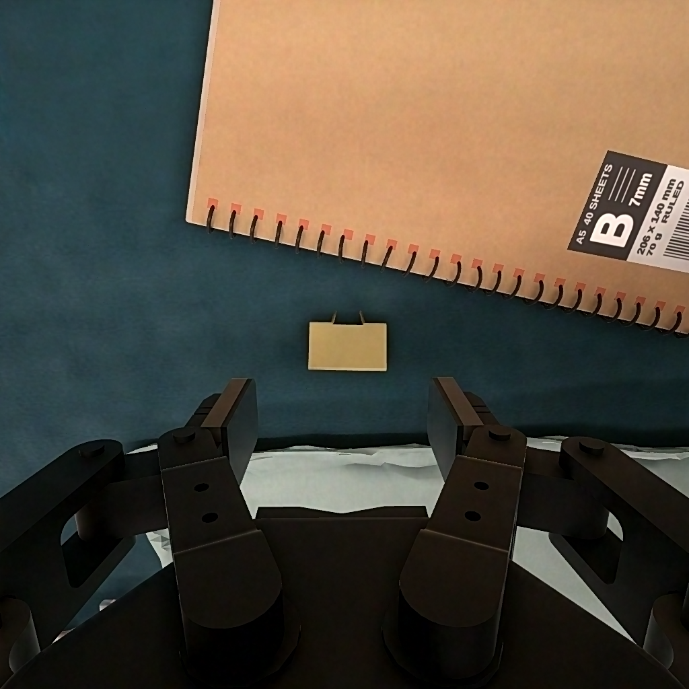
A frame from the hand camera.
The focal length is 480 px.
[request] What's the front-to-back distance from the spot at pixel [516, 5] to the spot at pixel [521, 548], relative to the camera? Use mm.
[reply] Approx. 75 mm
[request] Is the gold binder clip at [356, 352] less than 400 mm away from where the picture was taken? Write 1 for yes and 0 for no.
[reply] 1
[request] Which of the two, the spot at pixel [54, 283] or the spot at pixel [82, 613], is further from the camera?
[reply] The spot at pixel [82, 613]
[request] Estimate the camera's range to the spot at pixel [168, 544]. Use mm.
[reply] Approx. 227 mm
[request] I want to know how far the spot at pixel [40, 436] is from the camera. Use mm.
[reply] Approx. 221 mm
[request] Check whether the distance from the camera to the spot at pixel [142, 147] exceeds 87 mm. Write 1 for yes and 0 for no.
[reply] 1
